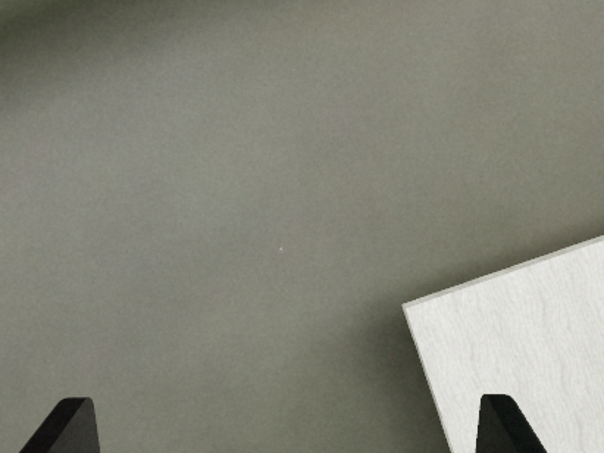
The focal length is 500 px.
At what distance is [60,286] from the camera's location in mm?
582

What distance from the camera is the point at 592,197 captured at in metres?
0.577

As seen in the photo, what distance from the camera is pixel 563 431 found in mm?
494

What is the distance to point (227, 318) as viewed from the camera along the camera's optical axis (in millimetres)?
584

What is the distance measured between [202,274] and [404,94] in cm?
31.2

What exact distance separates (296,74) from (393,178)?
0.164m

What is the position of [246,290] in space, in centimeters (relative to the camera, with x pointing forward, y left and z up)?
(58.2, 6.5, -7.4)

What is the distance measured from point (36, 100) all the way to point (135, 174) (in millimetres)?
139

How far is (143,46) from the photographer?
0.568m

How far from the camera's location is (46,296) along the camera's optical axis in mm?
582

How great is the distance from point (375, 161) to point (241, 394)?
1.027 ft

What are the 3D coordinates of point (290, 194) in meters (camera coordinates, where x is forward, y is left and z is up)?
(0.577, 0.014, 0.037)

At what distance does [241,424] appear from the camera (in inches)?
23.22

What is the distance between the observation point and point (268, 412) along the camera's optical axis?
589 millimetres

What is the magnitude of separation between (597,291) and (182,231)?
1.448 feet

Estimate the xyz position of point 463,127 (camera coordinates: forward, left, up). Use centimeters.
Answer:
(57.3, -18.7, 11.5)

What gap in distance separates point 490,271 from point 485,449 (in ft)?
1.659

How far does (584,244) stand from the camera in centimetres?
49.3
